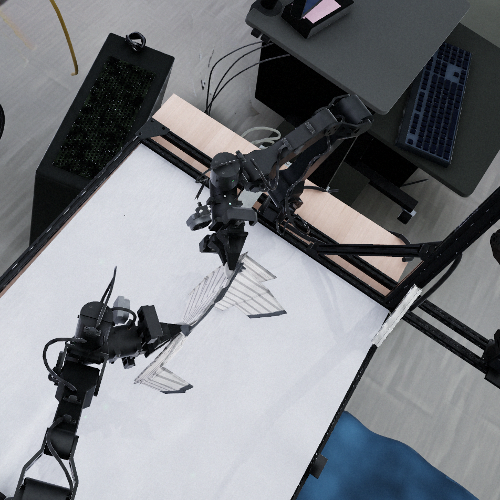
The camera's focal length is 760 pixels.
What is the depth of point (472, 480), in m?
2.433
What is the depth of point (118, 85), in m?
2.328
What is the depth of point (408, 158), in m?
2.001
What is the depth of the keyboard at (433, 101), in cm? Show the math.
Actual size ≈ 15.3 cm
Opposite edges: (407, 95), (461, 108)
Size in the image = √((461 − 407)² + (108 − 95)²) = 56 px
Depth = focal length × actual size / size in the image = 760 × 15.3 / 56 = 207.6 cm
